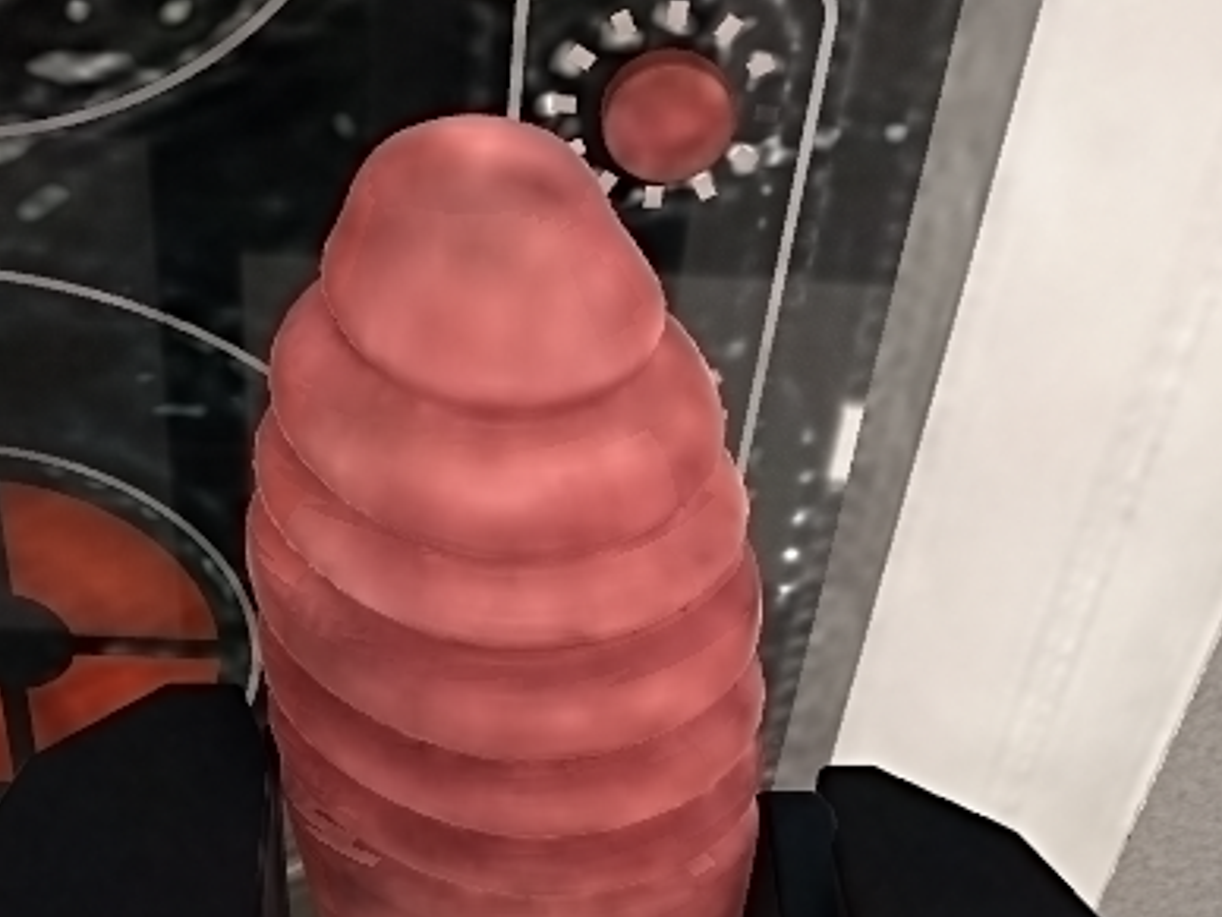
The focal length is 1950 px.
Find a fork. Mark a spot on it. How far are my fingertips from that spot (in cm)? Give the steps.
Where the fingertips would meet: pixel (516, 874), depth: about 10.0 cm
Fork: pixel (448, 814), depth: about 8.1 cm
Ahead = object depth - fingertip depth = 8.1 - 10.0 = -1.9 cm
Right of the fingertips: about -0.3 cm
Down from the fingertips: about -0.4 cm
Total distance = sqrt(ahead^2 + right^2 + down^2) = sqrt((-1.9)^2 + (-0.3)^2 + (-0.4)^2) = 2.0 cm
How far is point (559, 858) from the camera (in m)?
0.083
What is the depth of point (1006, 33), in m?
0.181
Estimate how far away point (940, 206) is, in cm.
19.4
